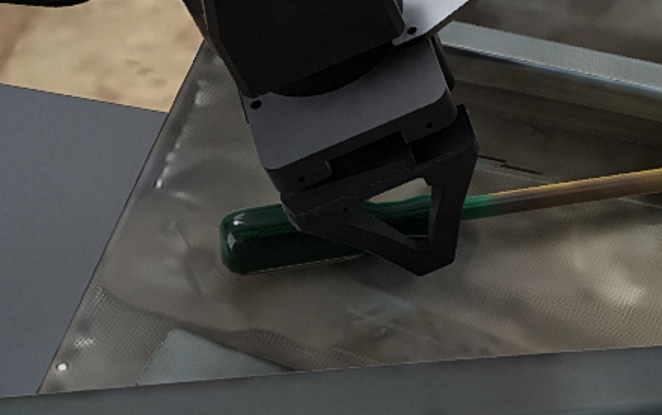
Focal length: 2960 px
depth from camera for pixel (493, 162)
109.3 cm
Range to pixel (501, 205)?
106.0 cm
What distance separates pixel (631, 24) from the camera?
114.5 cm
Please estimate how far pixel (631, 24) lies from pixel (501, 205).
12.3 cm
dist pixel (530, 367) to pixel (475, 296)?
7.3 cm
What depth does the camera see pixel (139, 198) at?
108.3 cm
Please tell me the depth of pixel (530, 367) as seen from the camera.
97.8 cm
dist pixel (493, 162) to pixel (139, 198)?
13.1 cm
